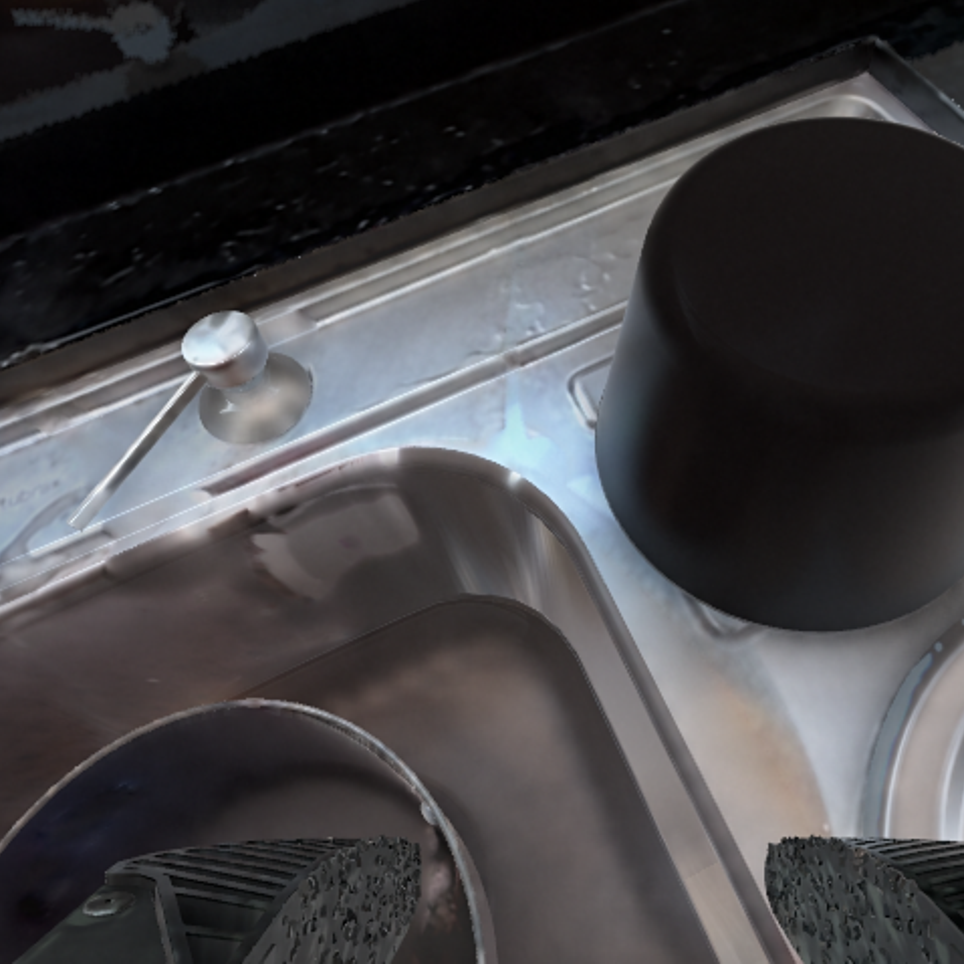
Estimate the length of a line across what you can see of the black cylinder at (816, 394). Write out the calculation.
Real size ≈ 15.4 cm
Edge pixels: (741, 621), (906, 125)
Apparent size = √((906 − 741)² + (621 − 125)²) = 523 px
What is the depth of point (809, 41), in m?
0.37
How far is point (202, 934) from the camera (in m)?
0.08
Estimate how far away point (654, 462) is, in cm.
23.6
